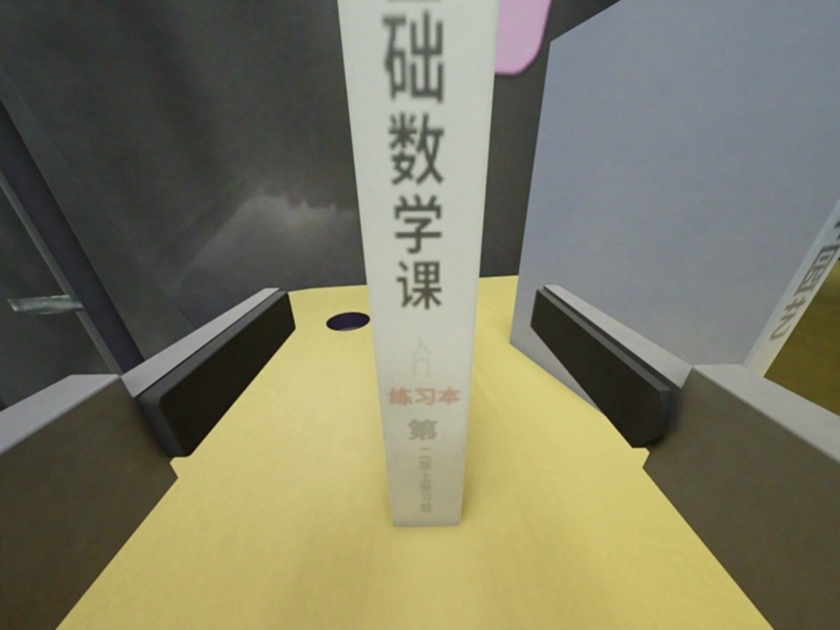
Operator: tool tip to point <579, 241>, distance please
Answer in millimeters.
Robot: About 174 millimeters from point <579, 241>.
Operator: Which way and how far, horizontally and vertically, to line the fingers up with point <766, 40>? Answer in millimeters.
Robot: 140 millimeters right and 86 millimeters up should do it.
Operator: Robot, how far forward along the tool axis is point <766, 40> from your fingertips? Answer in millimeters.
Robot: 65 millimeters more.
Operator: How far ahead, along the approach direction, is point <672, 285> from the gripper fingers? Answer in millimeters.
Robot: That'd be 65 millimeters.
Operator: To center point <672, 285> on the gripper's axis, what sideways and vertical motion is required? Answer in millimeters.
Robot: The alignment correction needed for point <672, 285> in the end effector's frame is 143 millimeters right and 16 millimeters down.
